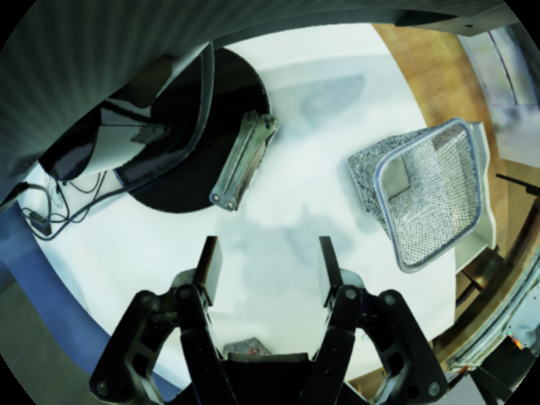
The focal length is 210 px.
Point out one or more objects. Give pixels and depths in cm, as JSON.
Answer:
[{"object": "multitool", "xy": [249, 145], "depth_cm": 18.5}, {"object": "gray pen holder", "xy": [381, 160], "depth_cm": 11.3}]

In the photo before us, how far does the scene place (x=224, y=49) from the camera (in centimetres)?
17.3

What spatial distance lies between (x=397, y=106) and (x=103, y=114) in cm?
26.4

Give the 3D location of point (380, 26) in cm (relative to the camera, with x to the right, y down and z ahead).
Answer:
(55.3, -88.4, 70.9)

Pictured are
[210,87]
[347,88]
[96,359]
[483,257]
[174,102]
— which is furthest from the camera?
[483,257]

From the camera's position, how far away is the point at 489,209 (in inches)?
11.77

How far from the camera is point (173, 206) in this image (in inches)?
8.85

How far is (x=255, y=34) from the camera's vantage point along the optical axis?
0.092 meters

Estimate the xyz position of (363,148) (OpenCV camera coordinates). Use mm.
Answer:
(102, -59, 214)

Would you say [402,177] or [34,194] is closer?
[402,177]

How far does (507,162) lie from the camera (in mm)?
855

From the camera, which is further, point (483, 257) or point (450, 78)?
point (450, 78)

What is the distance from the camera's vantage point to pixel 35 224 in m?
0.246

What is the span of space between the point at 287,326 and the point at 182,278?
0.265 m

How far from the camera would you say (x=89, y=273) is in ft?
0.952

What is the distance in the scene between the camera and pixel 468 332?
0.299 m

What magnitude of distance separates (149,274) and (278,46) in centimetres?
34.7

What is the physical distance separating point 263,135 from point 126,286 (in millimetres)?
335
